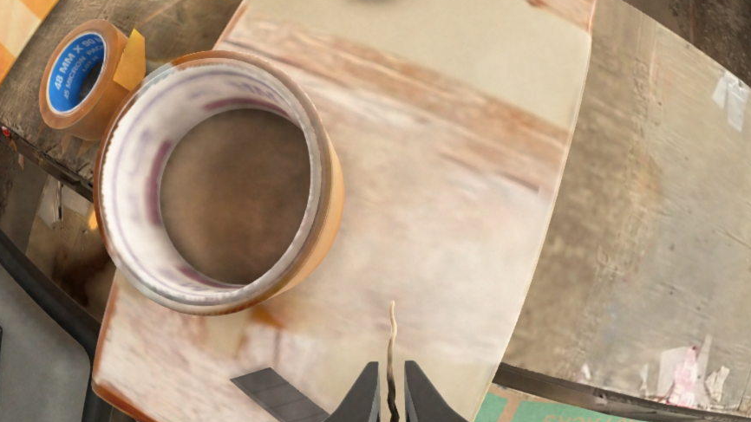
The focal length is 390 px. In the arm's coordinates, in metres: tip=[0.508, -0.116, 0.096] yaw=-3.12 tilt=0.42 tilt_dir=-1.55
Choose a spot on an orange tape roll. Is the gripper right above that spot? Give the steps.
Orange tape roll: pixel (168, 90)
Spot straight below the gripper: (391, 343)
Offset right in the picture ≈ -0.077 m
Offset up in the picture ≈ 0.095 m
Picture right, in the arm's axes = (cos(yaw), sin(yaw)) = (cos(-3.12), sin(-3.12)) = (-1.000, -0.022)
Picture up, in the arm's axes = (-sin(yaw), cos(yaw)) = (0.022, -1.000)
Move = offset right × picture right + offset up × picture up = -0.077 × (-1.000, -0.022) + 0.095 × (0.022, -1.000) = (0.079, -0.093) m
New position = tip + move = (0.508, -0.116) + (0.079, -0.093) = (0.587, -0.209) m
Length of the move = √(0.079² + (-0.093)²) = 0.122 m
Lined up (within 0.02 m)? 0.122 ≥ 0.02, so no
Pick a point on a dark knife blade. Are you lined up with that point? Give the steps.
Dark knife blade: pixel (284, 411)
Spot straight below the gripper: (391, 343)
Offset right in the picture ≈ -0.046 m
Offset up in the picture ≈ -0.031 m
Picture right, in the arm's axes = (cos(yaw), sin(yaw)) = (cos(-3.12), sin(-3.12)) = (-1.000, -0.022)
Picture up, in the arm's axes = (-sin(yaw), cos(yaw)) = (0.022, -1.000)
Move = offset right × picture right + offset up × picture up = -0.046 × (-1.000, -0.022) + (-0.031) × (0.022, -1.000) = (0.045, 0.032) m
New position = tip + move = (0.508, -0.116) + (0.045, 0.032) = (0.553, -0.084) m
Length of the move = √(0.045² + 0.032²) = 0.055 m
Lined up (within 0.02 m)? 0.055 ≥ 0.02, so no
